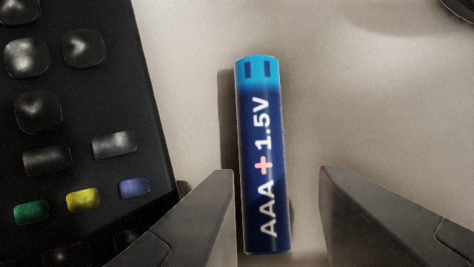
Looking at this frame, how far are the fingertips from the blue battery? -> 0.6 centimeters
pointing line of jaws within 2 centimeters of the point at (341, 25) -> No
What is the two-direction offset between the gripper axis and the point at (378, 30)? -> Right 2.9 centimeters / up 2.8 centimeters
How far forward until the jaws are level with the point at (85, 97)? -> 0.5 centimeters
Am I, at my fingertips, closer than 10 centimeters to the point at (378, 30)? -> Yes
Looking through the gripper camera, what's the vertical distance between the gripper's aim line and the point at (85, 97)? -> Up 2.0 centimeters
